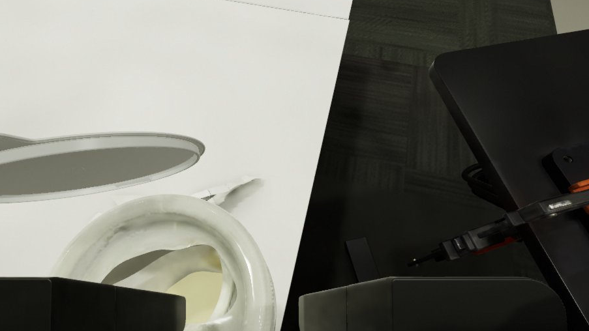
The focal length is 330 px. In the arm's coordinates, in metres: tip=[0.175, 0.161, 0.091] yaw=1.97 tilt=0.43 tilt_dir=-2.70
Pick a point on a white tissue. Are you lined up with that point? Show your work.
White tissue: at (214, 197)
Spot straight below the gripper: (245, 312)
Error right in the image ≈ -0.046 m
Error up in the image ≈ 0.130 m
Image right, in the arm's axes = (cos(yaw), sin(yaw)) = (cos(1.97), sin(1.97)) = (-0.389, 0.921)
Image up, in the arm's axes = (-sin(yaw), cos(yaw)) = (-0.921, -0.389)
Move = error right × image right + error up × image up = -0.046 × (-0.389, 0.921) + 0.130 × (-0.921, -0.389) = (-0.102, -0.093) m
New position = tip + move = (0.175, 0.161) + (-0.102, -0.093) = (0.073, 0.068) m
Distance to move = √((-0.102)² + (-0.093)²) = 0.138 m
Lined up (within 0.02 m)? 0.138 ≥ 0.02, so no
